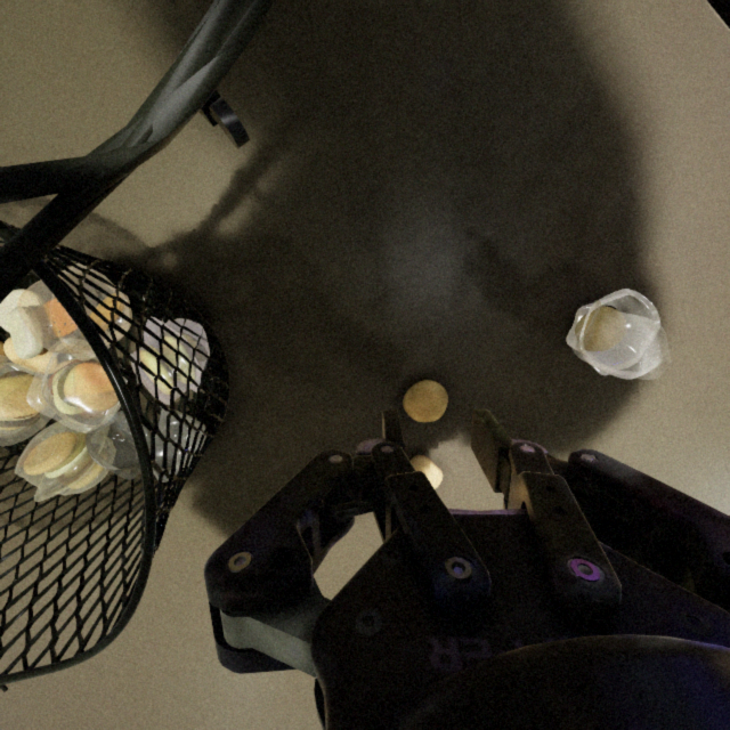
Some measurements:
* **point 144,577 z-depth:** 9.7 centimetres
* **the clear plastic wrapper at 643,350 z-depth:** 14.4 centimetres
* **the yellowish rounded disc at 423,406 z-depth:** 18.8 centimetres
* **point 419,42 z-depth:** 15.1 centimetres
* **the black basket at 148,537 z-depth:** 9.3 centimetres
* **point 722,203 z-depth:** 16.7 centimetres
